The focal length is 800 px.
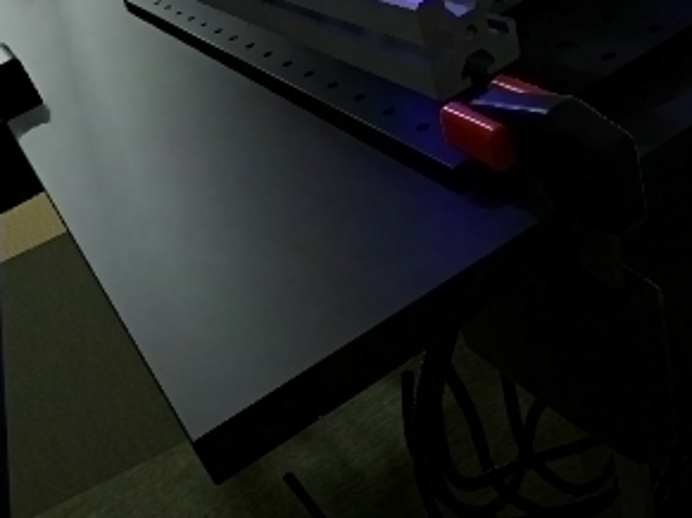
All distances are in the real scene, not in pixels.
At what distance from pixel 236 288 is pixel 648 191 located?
15.8 cm

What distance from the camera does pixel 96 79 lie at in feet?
1.797

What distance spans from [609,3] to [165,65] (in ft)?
0.943

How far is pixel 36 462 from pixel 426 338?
1.303m

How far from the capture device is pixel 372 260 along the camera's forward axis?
0.294 meters

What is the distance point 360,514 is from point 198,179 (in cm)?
83.4

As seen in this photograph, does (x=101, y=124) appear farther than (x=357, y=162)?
Yes

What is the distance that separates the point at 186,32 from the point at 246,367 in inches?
13.05

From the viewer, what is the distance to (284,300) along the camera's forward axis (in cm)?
29.0

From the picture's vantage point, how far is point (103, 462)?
134.4 centimetres

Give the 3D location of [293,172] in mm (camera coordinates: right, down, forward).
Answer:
(-24, -40, 362)

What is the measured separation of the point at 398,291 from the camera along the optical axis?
10.87 inches

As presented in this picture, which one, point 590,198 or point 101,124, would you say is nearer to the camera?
point 590,198

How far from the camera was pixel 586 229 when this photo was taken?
283mm

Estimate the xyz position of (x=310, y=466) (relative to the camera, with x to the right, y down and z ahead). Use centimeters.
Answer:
(-5.6, 31.4, 120.6)

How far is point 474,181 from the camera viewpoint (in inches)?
12.20

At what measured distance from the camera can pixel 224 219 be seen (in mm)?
347

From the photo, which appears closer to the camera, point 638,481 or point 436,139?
point 436,139

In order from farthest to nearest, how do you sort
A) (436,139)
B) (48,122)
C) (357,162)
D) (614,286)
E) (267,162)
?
(48,122)
(267,162)
(357,162)
(436,139)
(614,286)

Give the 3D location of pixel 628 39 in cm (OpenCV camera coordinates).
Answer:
(11.6, -9.1, 34.0)

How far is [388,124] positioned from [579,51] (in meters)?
0.086

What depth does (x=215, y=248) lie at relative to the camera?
0.331 m

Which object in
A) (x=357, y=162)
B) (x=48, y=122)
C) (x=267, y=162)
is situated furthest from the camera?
(x=48, y=122)
